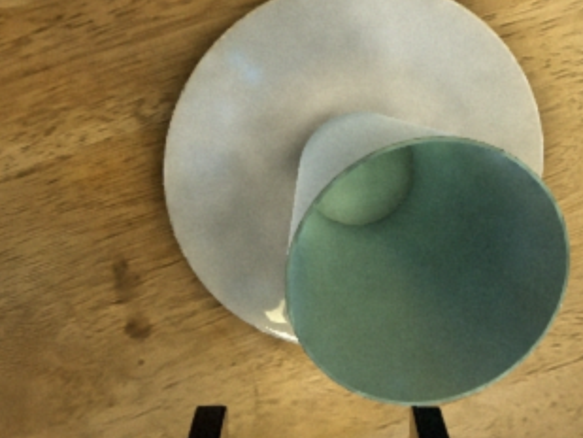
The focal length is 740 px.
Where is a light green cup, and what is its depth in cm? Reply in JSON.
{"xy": [406, 286], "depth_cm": 29.9}
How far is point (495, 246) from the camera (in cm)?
27.0
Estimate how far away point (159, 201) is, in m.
0.342
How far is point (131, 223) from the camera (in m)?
0.345
